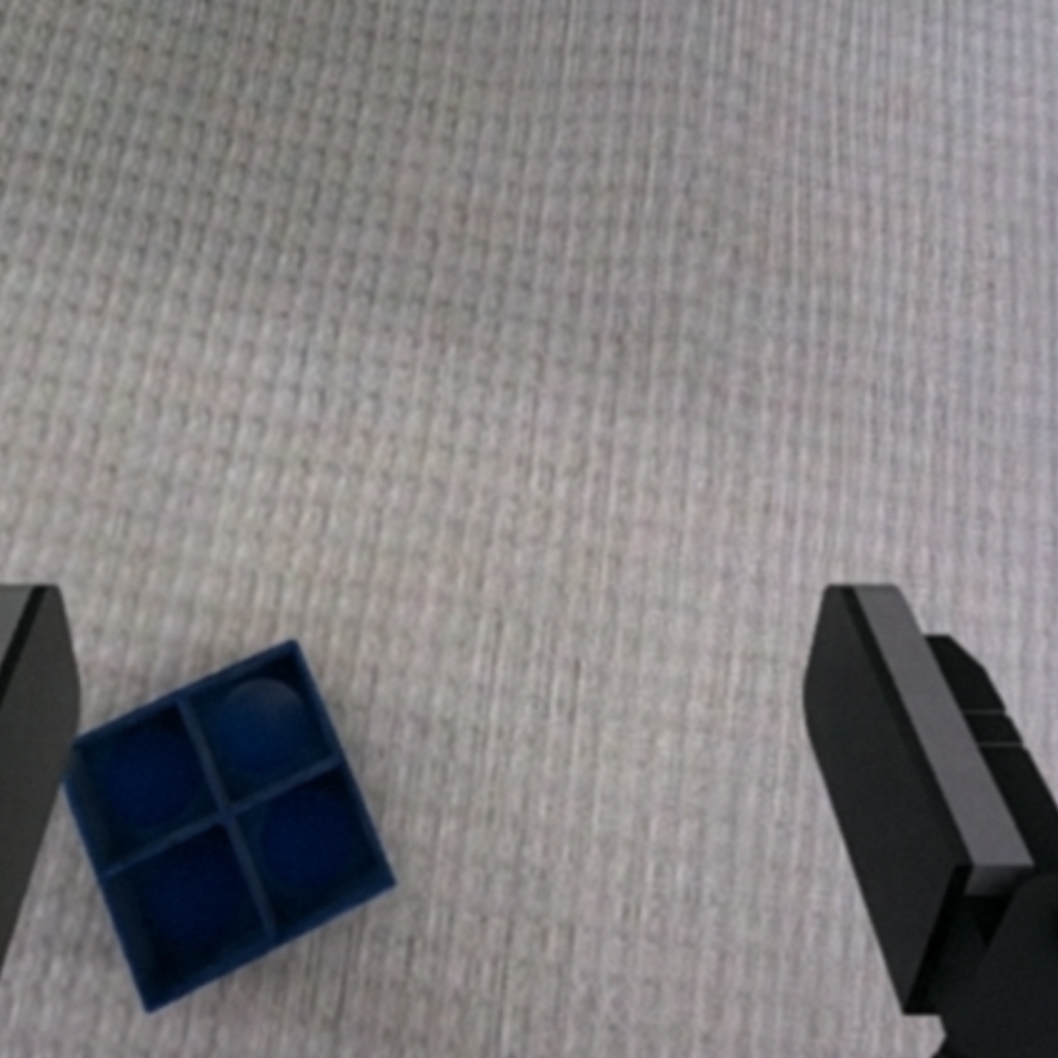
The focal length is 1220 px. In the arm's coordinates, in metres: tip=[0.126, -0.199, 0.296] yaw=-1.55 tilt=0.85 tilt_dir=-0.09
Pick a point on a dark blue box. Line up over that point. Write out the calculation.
Dark blue box: at (216, 861)
Spot straight below the gripper: (338, 673)
Gap right in the picture ≈ -0.032 m
Gap up in the picture ≈ -0.049 m
Picture right, in the arm's axes = (cos(yaw), sin(yaw)) = (cos(-1.55), sin(-1.55)) = (0.021, -1.000)
Picture up, in the arm's axes = (-sin(yaw), cos(yaw)) = (1.000, 0.021)
Move = gap right × picture right + gap up × picture up = -0.032 × (0.021, -1.000) + (-0.049) × (1.000, 0.021) = (-0.050, 0.031) m
Target = tip + move = (0.126, -0.199) + (-0.050, 0.031) = (0.076, -0.168) m
Length of the move = √((-0.050)² + 0.031²) = 0.059 m
Already lined up (within 0.02 m)? 0.059 ≥ 0.02, so no
